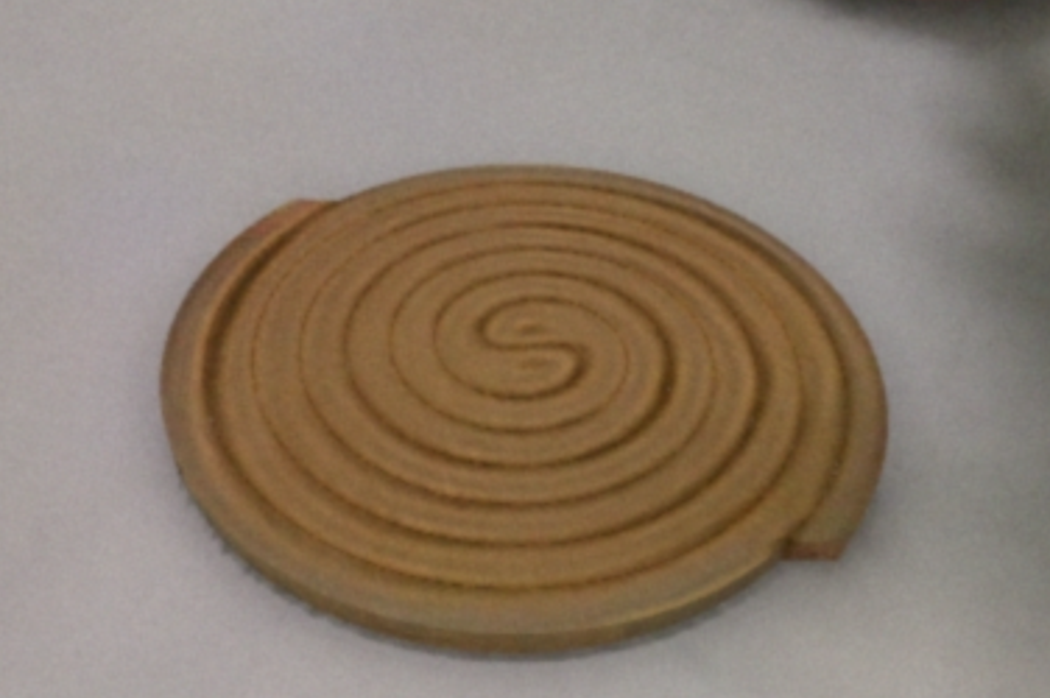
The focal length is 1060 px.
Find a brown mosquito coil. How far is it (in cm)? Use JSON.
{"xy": [439, 515], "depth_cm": 15.3}
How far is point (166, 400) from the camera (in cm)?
16.6
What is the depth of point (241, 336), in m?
0.177
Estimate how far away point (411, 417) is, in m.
0.167
